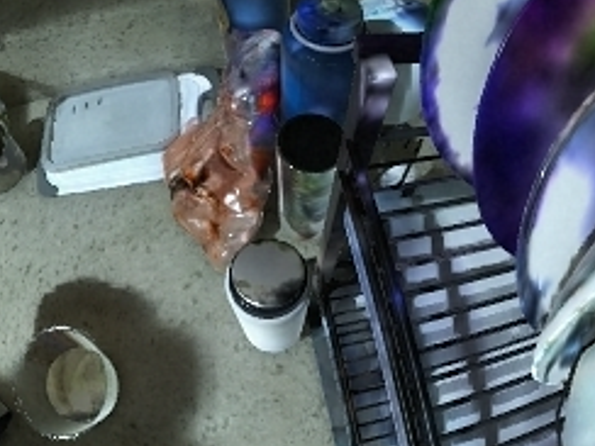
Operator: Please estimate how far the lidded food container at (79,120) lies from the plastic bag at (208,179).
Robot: About 28.7 centimetres.
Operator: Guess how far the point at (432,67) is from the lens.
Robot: About 19.3 centimetres.
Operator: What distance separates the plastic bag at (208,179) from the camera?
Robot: About 54.5 centimetres.
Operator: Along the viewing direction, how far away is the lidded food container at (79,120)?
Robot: About 65.1 centimetres.
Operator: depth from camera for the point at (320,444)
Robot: About 49.0 centimetres.
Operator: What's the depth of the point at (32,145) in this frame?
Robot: About 64.4 centimetres.
